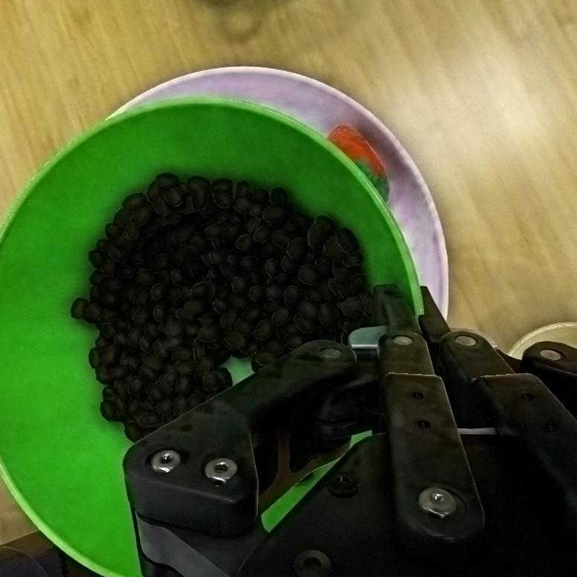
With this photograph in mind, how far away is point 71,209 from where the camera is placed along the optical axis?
0.670ft

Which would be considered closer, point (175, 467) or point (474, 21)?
point (175, 467)

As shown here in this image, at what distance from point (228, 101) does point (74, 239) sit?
8.8 cm

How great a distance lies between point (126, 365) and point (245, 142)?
108mm

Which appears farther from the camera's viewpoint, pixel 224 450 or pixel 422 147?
pixel 422 147

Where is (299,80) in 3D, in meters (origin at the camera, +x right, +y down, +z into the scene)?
(0.006, -0.111, 0.287)

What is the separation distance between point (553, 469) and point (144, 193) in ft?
0.594

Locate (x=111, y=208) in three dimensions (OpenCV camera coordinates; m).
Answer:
(-0.071, -0.032, 0.214)

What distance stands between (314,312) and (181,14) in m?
0.232

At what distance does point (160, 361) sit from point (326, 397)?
0.122 meters

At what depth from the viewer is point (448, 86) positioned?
0.288 meters

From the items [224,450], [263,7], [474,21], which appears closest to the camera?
[224,450]

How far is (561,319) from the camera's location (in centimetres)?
26.3

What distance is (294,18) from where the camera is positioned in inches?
12.37

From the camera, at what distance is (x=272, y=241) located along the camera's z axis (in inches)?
8.32

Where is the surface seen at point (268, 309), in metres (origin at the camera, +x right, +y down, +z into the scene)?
(-0.008, 0.009, 0.213)

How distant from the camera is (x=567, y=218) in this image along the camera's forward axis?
26.6cm

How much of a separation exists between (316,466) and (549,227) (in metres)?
0.207

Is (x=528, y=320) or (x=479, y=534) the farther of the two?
(x=528, y=320)

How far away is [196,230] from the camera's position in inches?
8.89

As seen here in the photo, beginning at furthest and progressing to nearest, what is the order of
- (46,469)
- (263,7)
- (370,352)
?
(263,7) > (46,469) > (370,352)

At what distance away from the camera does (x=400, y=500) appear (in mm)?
74

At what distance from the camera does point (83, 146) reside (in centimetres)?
18.7
